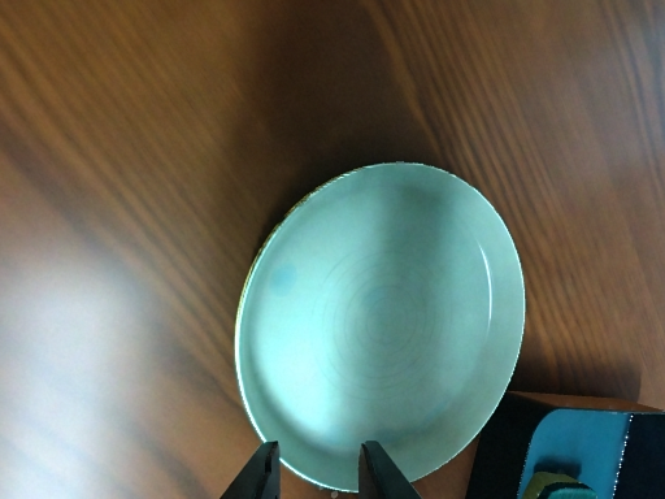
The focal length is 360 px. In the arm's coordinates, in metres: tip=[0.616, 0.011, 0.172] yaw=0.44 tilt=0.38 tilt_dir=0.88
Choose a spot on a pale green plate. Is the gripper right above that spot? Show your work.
Pale green plate: pixel (434, 355)
Going straight down, the gripper lands at: (251, 332)
Error right in the image ≈ 0.119 m
Error up in the image ≈ -0.029 m
Image right, in the arm's axes = (cos(yaw), sin(yaw)) = (cos(0.44), sin(0.44)) = (0.905, 0.426)
Image up, in the arm's axes = (-sin(yaw), cos(yaw)) = (-0.426, 0.905)
Move = error right * image right + error up * image up = 0.119 * (0.905, 0.426) + (-0.029) * (-0.426, 0.905) = (0.120, 0.024) m
Goal = tip + move = (0.616, 0.011) + (0.120, 0.024) = (0.736, 0.035) m
Distance to move = sqrt(0.120^2 + 0.024^2) = 0.122 m
Lined up (within 0.02 m)? 0.122 >= 0.02, so no
